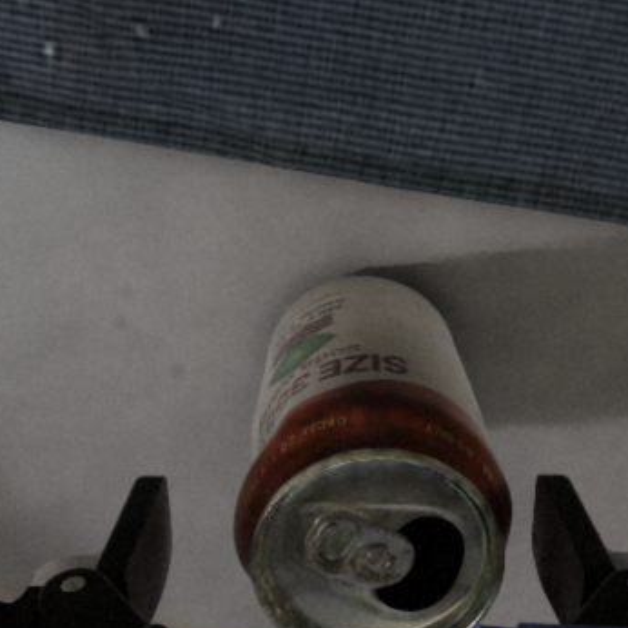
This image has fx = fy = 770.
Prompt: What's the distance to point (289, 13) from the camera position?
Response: 24.1 centimetres

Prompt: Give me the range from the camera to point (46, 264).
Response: 27.1 centimetres

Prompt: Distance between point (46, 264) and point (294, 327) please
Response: 9.6 centimetres

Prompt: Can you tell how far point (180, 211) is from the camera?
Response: 26.4 centimetres

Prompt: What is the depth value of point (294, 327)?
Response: 23.6 centimetres

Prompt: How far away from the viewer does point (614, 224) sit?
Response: 26.1 centimetres

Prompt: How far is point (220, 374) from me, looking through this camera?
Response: 28.3 centimetres

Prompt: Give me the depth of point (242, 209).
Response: 26.3 centimetres

